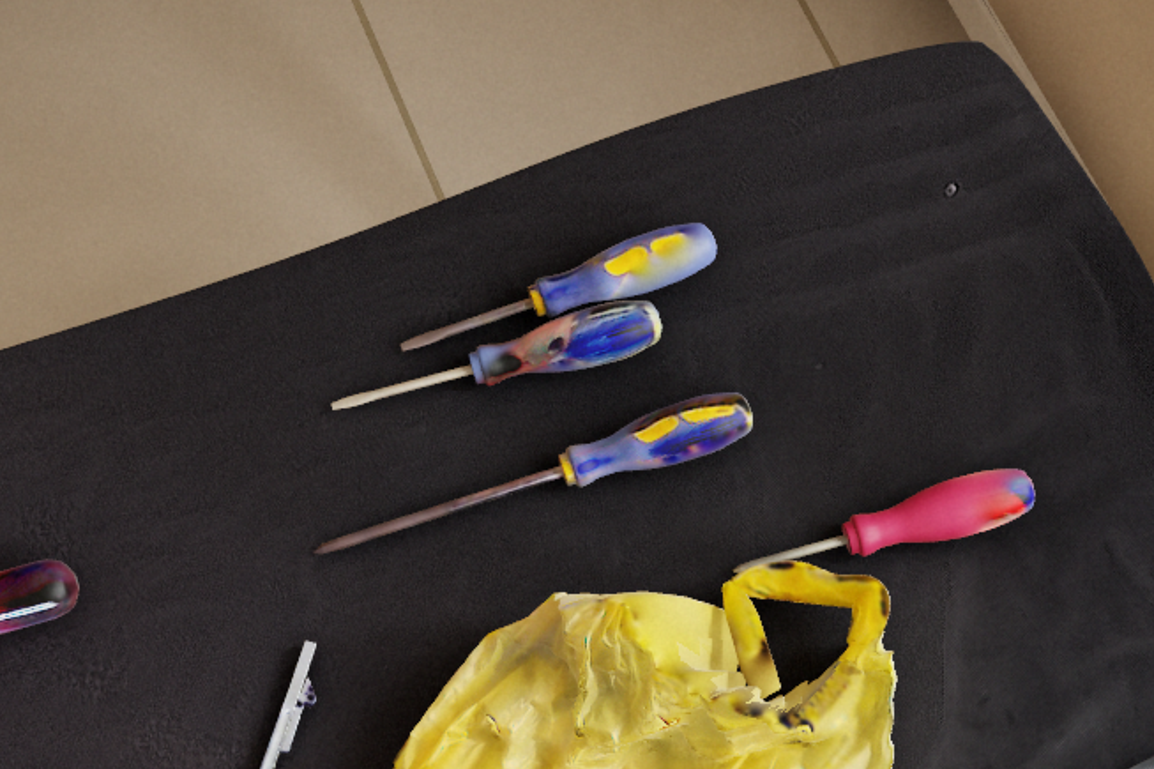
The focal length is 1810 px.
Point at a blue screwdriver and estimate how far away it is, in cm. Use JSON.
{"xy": [624, 336], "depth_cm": 91.2}
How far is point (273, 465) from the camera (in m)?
0.889
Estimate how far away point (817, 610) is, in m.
0.890
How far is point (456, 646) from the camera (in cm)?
86.0
